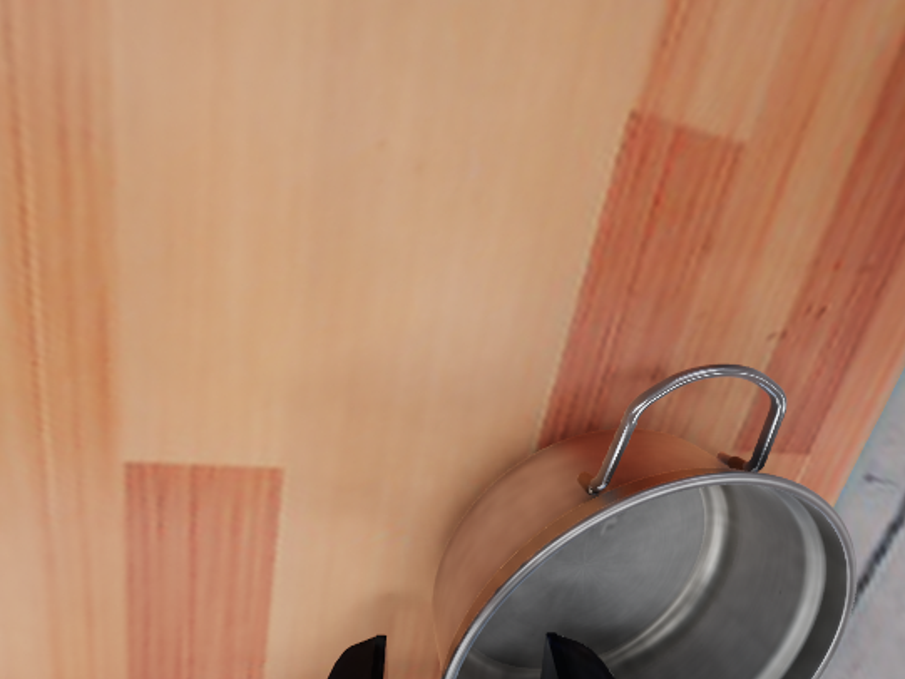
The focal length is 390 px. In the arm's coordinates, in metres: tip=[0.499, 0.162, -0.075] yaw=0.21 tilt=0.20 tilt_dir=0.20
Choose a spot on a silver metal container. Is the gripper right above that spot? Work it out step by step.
Silver metal container: at (733, 581)
Going straight down, the gripper lands at: (447, 605)
Gap right in the picture ≈ 0.084 m
Gap up in the picture ≈ -0.001 m
Picture right, in the arm's axes = (cos(yaw), sin(yaw)) = (cos(0.21), sin(0.21)) = (0.978, 0.208)
Picture up, in the arm's axes = (-sin(yaw), cos(yaw)) = (-0.208, 0.978)
Move = gap right × picture right + gap up × picture up = 0.084 × (0.978, 0.208) + (-0.001) × (-0.208, 0.978) = (0.082, 0.016) m
Target = tip + move = (0.499, 0.162) + (0.082, 0.016) = (0.581, 0.178) m
Length of the move = √(0.082² + 0.016²) = 0.084 m
Lined up (within 0.02 m)? 0.084 ≥ 0.02, so no
